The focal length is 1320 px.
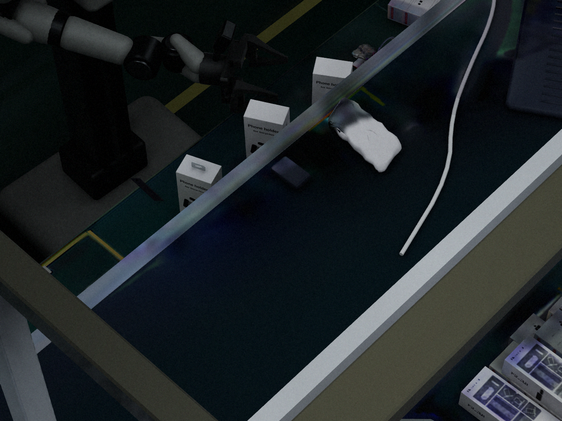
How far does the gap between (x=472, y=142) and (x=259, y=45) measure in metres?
0.518

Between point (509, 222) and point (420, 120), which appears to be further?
point (420, 120)

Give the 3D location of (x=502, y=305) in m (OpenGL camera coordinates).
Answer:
(0.167, -0.072, -0.997)

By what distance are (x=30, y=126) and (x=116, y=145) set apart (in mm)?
567

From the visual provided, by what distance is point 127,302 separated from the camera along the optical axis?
1825 millimetres

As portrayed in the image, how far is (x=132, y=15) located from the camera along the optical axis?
363.8cm

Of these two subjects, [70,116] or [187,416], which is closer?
[187,416]

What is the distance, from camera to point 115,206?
7.762 feet

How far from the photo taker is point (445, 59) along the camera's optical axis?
209.8 cm

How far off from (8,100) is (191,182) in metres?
1.433

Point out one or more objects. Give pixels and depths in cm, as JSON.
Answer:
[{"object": "flat box", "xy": [530, 372], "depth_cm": 206.6}, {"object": "white cable", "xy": [413, 233], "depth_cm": 188.6}, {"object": "dark rectangular block", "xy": [280, 168], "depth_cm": 195.0}, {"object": "white bag", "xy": [364, 137], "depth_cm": 198.0}]

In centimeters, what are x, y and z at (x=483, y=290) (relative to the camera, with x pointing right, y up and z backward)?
(15.4, -6.1, -100.4)

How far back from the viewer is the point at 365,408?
0.943 m

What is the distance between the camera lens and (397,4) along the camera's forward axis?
8.571 feet

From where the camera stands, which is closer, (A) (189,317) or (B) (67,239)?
(A) (189,317)

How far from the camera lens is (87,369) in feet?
3.124

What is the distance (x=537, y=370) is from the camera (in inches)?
81.40

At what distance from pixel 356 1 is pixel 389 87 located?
5.422 ft
